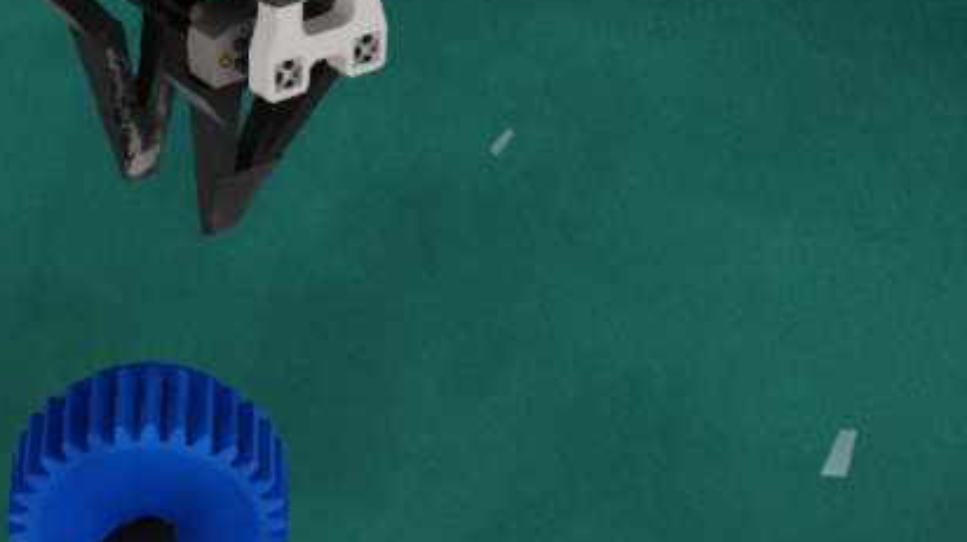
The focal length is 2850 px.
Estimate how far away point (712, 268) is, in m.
1.150
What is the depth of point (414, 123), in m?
1.154
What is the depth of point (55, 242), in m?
1.144
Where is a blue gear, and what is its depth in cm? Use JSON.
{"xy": [146, 451], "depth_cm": 96.6}
